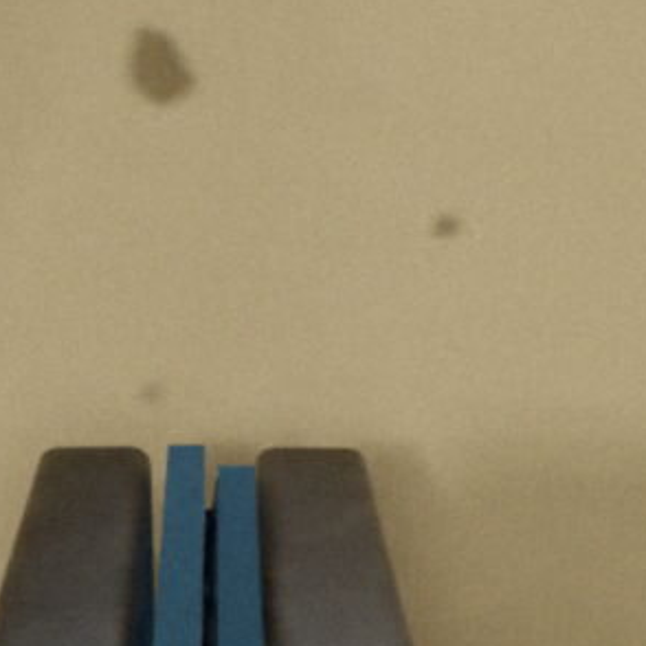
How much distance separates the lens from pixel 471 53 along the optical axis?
0.138 m

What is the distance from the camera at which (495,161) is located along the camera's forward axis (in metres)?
0.131

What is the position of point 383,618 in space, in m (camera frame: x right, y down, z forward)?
(0.003, 0.013, 0.066)

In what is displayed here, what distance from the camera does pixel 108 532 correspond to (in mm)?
73

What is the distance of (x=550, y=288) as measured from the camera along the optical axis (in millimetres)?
124

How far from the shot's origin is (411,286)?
12.4cm

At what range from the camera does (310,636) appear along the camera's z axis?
0.065m

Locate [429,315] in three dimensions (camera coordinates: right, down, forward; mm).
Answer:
(9, -1, 122)

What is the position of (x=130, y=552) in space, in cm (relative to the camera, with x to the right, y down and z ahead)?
(-0.9, 1.1, 7.1)

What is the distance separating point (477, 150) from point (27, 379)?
0.044 meters

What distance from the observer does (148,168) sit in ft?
0.421

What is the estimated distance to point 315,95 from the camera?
0.134 meters

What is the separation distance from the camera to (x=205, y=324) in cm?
12.0
